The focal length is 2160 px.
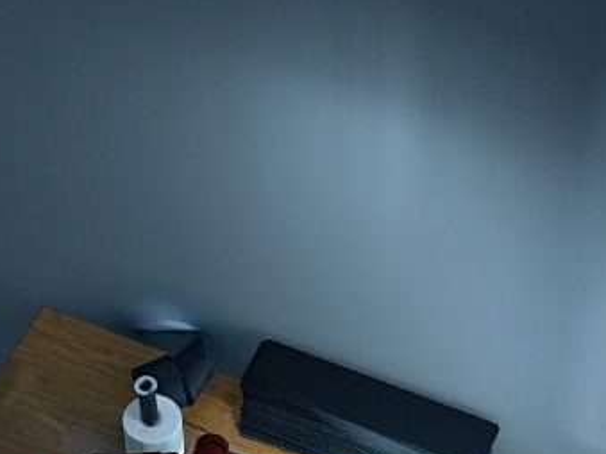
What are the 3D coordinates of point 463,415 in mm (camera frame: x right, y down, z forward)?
(285, 335, 3826)

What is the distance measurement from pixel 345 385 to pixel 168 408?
325mm

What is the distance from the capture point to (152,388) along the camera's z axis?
381.3cm

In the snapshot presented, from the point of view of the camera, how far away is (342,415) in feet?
12.57

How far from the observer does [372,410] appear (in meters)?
3.84

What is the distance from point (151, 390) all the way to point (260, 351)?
0.23 m

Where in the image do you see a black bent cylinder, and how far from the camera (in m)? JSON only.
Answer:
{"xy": [201, 370], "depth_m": 3.999}

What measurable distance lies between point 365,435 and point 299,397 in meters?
0.14

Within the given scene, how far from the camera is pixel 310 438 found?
12.895ft

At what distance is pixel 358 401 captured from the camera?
3848mm

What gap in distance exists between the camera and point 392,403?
12.613ft

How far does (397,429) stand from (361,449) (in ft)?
0.33

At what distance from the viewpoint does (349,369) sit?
3891 mm

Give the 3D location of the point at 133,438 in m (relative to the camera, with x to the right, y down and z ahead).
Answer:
(-0.304, 0.379, 3.877)

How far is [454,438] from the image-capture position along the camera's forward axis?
3.80m
